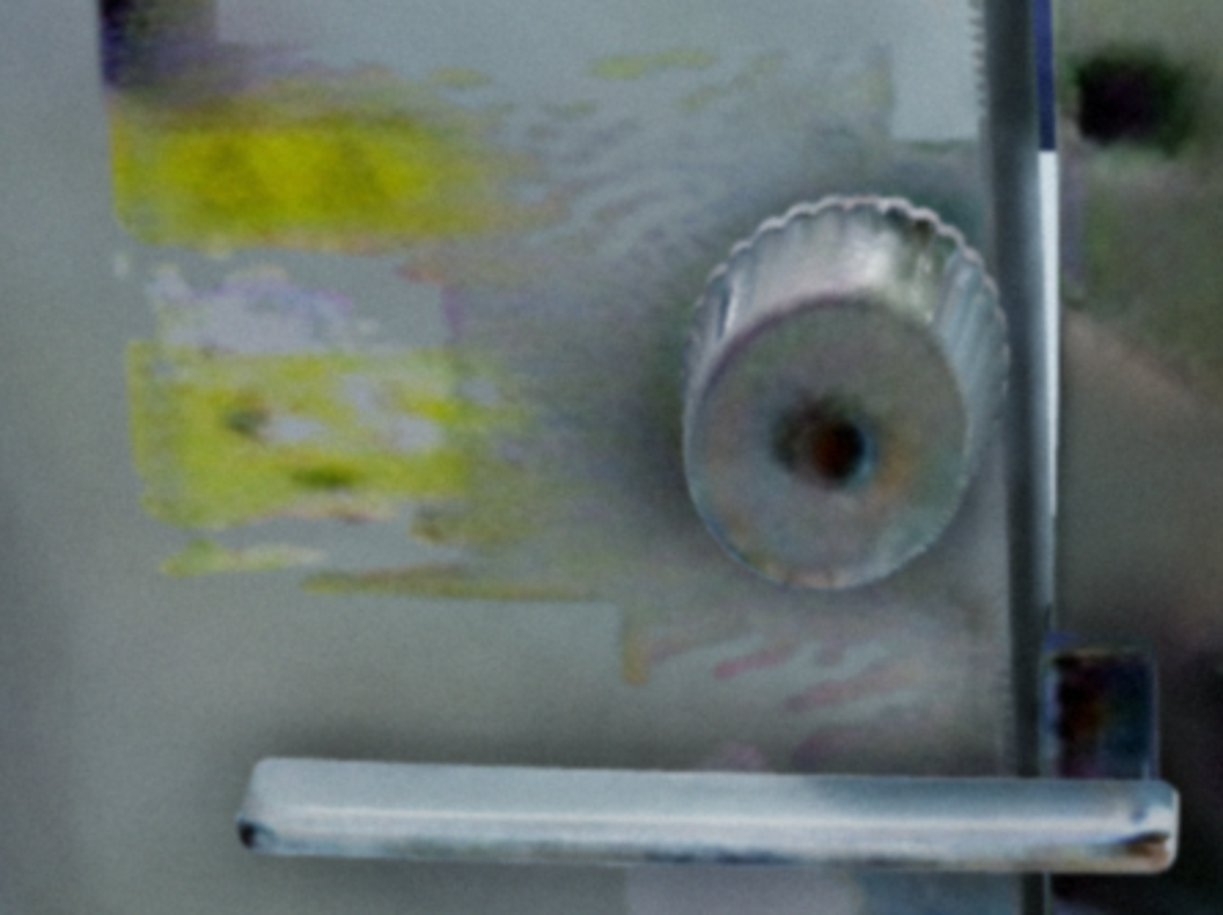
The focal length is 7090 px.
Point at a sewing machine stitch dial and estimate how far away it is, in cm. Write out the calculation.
Position in the image: (905, 344)
Edges: (843, 198), (843, 588)
Span in pixels = 588 − 198 = 390 px
Real span ≈ 4.7 cm
Depth = focal length × real span ÷ span in pixels = 7090 × 4.7 ÷ 390 = 85.4 cm
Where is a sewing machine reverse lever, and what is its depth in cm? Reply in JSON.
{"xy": [474, 809], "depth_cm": 86.9}
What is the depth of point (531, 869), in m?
0.899
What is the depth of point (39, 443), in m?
0.887
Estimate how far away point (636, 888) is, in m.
0.898
